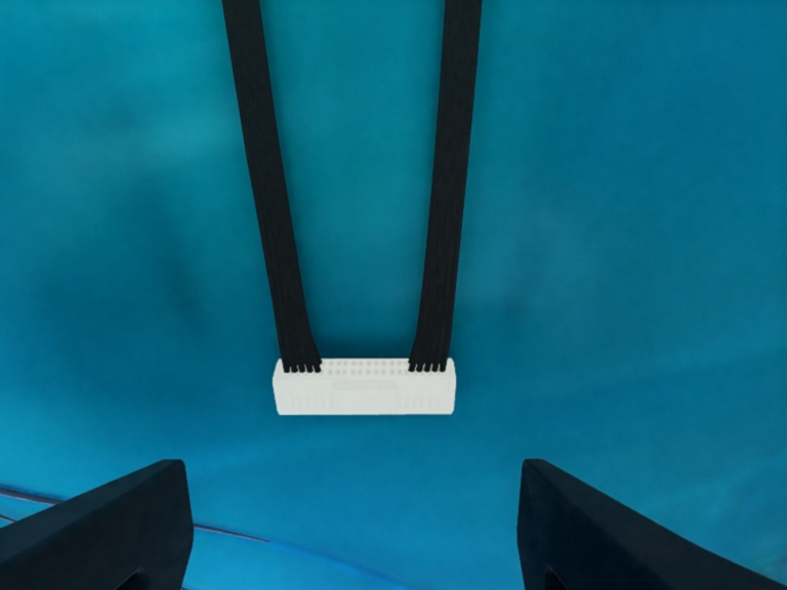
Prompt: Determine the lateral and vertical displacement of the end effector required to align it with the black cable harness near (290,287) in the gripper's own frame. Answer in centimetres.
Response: 1.0 to the left and 2.8 up

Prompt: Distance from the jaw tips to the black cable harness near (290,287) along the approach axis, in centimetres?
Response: 1.1

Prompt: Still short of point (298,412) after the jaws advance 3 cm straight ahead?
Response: nope

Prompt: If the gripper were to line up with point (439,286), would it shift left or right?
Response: right

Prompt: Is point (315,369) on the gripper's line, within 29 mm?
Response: yep

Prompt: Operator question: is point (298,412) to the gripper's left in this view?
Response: yep

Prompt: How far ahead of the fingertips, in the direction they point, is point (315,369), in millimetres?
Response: 14

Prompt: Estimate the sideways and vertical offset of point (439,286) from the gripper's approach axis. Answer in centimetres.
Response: 1.2 to the right and 2.8 up

